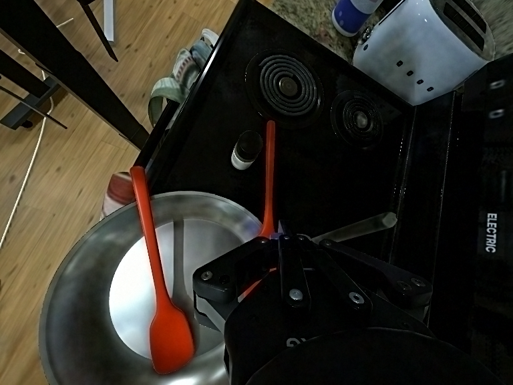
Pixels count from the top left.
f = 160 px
1. Move the jaws to point at the spice jar seen at (243,152): how far each way? A rough figure will do.
left 2 inches, up 3 inches
2. Give the straight-line distance between the red spatula seen at (163,336) and the tool tip. A rough figure will do.
approx. 10 inches
3. Do I correct left or right to get aligned with pixel (179,176)?
left
4. Is pixel (248,186) left or right of the gripper, and by how much? A rough figure will do.
left 2 inches
5. Robot self-check: advance 1.5 inches in gripper direction; still short of the red utensil seen at (268,213)?
yes
6. How far back from the lens is the stove seen at (254,93)? A rough figure will do.
approx. 14 inches
7. How far do I need to slide sideways to line up with pixel (495,173)? A rough figure will do.
right 15 inches
8. The stove seen at (254,93) — left of the gripper or not?
yes
